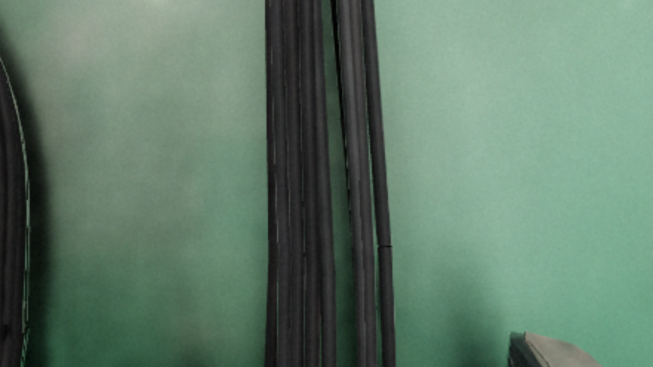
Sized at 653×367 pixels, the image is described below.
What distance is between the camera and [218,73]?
0.440 feet

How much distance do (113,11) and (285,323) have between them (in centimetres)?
9.1

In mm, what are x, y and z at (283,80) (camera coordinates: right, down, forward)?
(-8, -20, 101)

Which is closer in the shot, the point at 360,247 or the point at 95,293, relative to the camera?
the point at 360,247

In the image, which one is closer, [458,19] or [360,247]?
[360,247]

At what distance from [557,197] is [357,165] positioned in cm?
5.9

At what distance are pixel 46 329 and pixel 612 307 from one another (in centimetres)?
14.0

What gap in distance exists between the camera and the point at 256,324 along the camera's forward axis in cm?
13.2

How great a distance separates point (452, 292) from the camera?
12.9cm

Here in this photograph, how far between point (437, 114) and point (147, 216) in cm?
7.8

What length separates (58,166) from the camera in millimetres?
137

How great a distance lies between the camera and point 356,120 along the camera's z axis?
0.322 ft

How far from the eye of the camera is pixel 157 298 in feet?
0.44

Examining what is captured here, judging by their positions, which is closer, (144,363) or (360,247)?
(360,247)

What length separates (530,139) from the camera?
0.13 meters

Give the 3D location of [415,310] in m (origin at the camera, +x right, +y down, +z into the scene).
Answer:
(0.022, 0.031, 0.129)

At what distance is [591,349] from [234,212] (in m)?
0.10

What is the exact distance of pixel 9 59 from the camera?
0.14 metres

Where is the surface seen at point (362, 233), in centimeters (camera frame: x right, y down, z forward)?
(0.7, 1.0, 10.1)

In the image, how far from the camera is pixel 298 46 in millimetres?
99

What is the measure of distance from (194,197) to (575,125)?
9.8 cm
